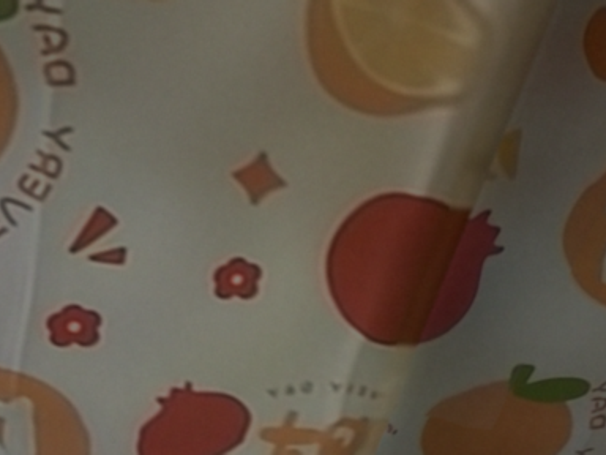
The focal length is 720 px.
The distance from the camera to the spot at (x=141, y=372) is 43 cm.
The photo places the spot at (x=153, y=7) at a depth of 34 cm.
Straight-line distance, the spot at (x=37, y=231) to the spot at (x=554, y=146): 29 cm.
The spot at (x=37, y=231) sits 38 cm from the camera.
